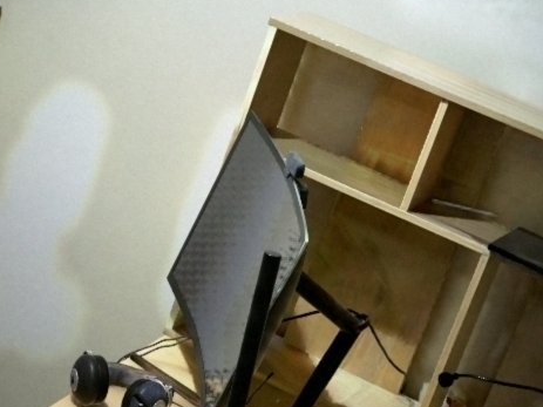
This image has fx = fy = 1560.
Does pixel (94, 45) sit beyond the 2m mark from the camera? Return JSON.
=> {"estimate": true}
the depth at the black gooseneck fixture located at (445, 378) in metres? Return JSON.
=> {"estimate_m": 3.16}
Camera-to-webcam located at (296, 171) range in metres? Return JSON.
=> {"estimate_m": 2.98}
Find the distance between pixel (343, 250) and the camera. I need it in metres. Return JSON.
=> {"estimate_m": 3.59}
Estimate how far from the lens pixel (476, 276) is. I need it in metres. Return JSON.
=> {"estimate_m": 3.26}
